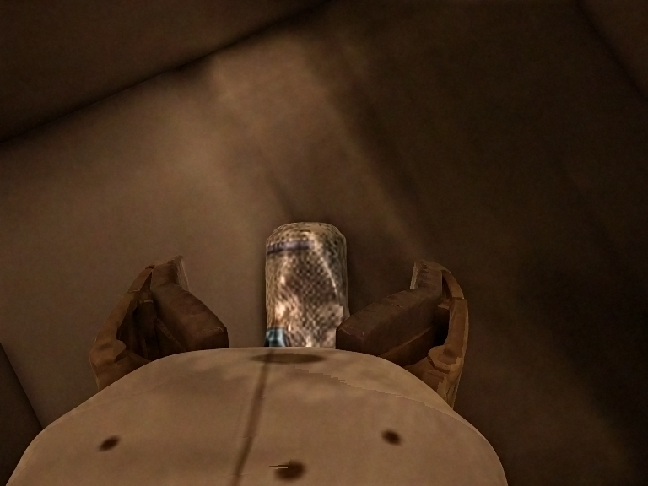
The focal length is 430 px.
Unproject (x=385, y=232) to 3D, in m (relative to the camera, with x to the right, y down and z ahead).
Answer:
(0.045, -0.008, 0.314)

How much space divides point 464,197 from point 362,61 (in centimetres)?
13.5

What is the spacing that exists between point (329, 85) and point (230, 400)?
0.984 ft

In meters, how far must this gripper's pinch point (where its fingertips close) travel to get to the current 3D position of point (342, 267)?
0.06

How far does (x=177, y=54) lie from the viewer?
0.30 metres

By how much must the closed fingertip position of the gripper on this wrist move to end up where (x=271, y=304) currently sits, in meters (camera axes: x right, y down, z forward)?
(-0.021, 0.019, 0.049)

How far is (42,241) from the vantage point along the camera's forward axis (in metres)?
0.27

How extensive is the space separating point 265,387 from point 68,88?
0.28 meters

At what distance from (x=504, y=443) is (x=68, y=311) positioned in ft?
0.98

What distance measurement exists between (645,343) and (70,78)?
17.68 inches

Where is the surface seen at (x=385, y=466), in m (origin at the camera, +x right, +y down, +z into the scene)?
(0.008, 0.030, 0.057)

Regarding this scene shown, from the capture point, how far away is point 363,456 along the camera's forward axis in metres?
0.06

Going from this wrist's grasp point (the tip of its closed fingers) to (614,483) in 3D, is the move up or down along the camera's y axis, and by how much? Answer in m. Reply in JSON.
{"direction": "down", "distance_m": 0.153}

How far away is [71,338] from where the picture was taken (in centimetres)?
26.1

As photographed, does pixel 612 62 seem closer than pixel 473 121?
No

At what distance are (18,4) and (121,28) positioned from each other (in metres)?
0.06

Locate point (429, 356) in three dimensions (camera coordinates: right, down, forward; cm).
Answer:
(2.6, 2.8, 10.7)

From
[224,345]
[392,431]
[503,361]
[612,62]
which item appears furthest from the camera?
[612,62]

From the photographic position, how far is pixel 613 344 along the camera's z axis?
0.33m

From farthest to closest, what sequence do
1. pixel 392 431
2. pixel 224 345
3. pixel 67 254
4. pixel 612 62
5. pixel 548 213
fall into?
pixel 612 62 > pixel 548 213 > pixel 67 254 > pixel 224 345 > pixel 392 431

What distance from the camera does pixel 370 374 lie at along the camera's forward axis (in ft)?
0.27

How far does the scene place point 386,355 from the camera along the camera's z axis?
0.407ft

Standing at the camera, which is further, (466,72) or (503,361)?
(466,72)

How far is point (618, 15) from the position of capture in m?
0.38

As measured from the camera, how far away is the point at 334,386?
0.07 meters

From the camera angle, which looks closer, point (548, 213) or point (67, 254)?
point (67, 254)

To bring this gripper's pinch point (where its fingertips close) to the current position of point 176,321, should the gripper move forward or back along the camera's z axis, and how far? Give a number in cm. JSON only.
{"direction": "back", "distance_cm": 7.6}
